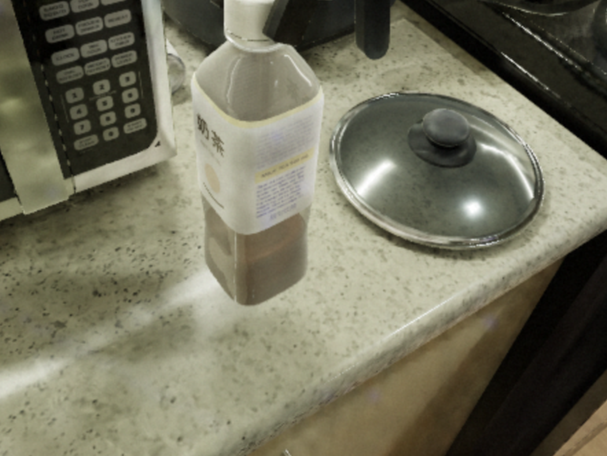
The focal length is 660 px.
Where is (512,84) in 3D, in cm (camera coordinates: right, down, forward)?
(22.0, -15.3, 67.8)

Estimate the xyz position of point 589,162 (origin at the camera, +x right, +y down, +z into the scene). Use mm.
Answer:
(271, -64, 615)

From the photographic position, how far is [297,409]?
1.485ft

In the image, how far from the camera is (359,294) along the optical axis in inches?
19.87

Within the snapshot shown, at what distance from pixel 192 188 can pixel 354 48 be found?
10.39 inches

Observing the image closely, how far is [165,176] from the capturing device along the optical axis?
0.567 meters

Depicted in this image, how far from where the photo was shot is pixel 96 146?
485mm

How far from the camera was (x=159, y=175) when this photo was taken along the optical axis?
0.568 m

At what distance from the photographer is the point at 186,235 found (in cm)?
52.9

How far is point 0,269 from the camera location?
0.497 meters

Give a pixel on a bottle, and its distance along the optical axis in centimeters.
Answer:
(280,121), 31.5 centimeters

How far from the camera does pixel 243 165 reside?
0.327m
